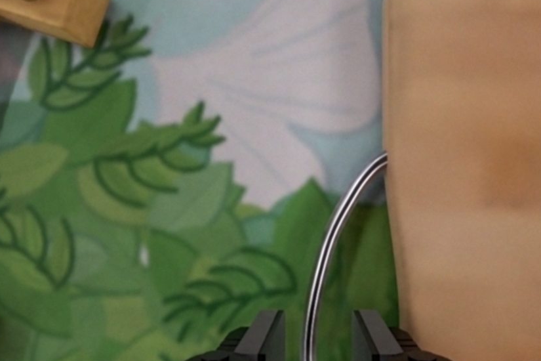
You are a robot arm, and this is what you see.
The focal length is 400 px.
Getting the fingertips onto the surface at [142, 196] requires moving 5.9 cm left, 4.3 cm up and 2.3 cm forward.
From the fingertips, the distance to the surface at [525, 340] comes to 6.0 cm.
